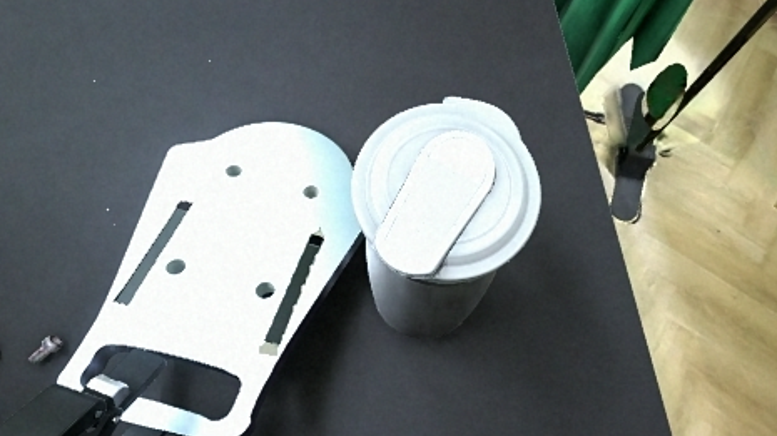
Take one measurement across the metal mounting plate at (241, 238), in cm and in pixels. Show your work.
Physical span ≈ 27.8 cm
Edges: (152, 429), (300, 125)
Span in the image = √((300 - 152)² + (429 - 125)²) = 338 px
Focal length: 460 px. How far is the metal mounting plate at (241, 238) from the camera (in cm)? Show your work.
Distance from the camera = focal length · physical span / span in the image = 460 · 27.8 / 338 = 37.8 cm
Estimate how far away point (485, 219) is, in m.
0.202
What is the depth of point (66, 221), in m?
0.418
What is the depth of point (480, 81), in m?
0.504
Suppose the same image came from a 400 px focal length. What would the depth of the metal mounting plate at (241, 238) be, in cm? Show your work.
Distance from the camera = focal length · physical span / span in the image = 400 · 27.8 / 338 = 32.9 cm
